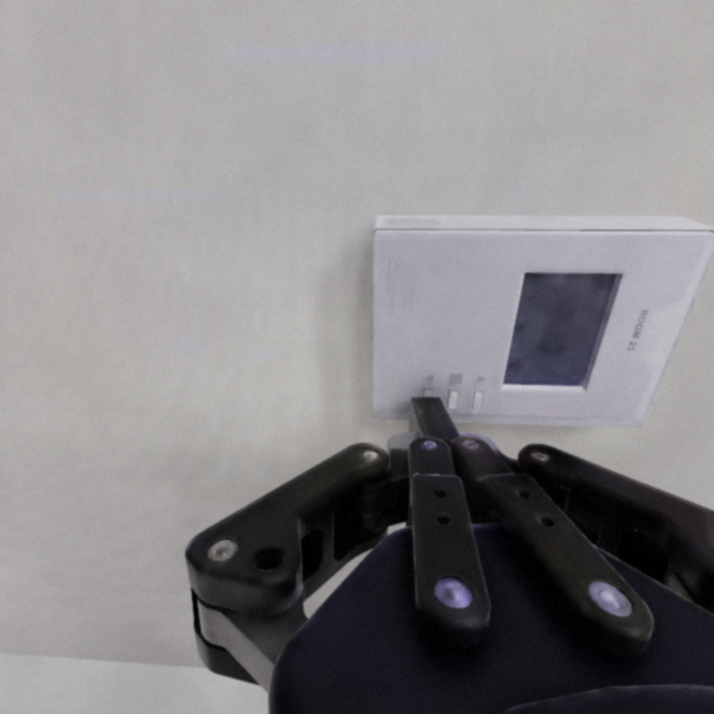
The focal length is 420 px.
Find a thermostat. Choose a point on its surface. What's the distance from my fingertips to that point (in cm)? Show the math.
Where the fingertips would meet: at (423, 419), depth ≈ 17.0 cm
Thermostat: at (606, 309), depth ≈ 15.1 cm
Ahead = object depth − fingertip depth = 15.1 − 17.0 = -1.9 cm
Right of the fingertips ≈ 6.3 cm
Down from the fingertips ≈ -4.2 cm
Distance = √(ahead² + right² + down²) = √((-1.9)² + 6.3² + (-4.2)²) = 7.8 cm
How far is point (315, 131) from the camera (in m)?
0.149
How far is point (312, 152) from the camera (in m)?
0.152
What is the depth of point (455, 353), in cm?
16.1
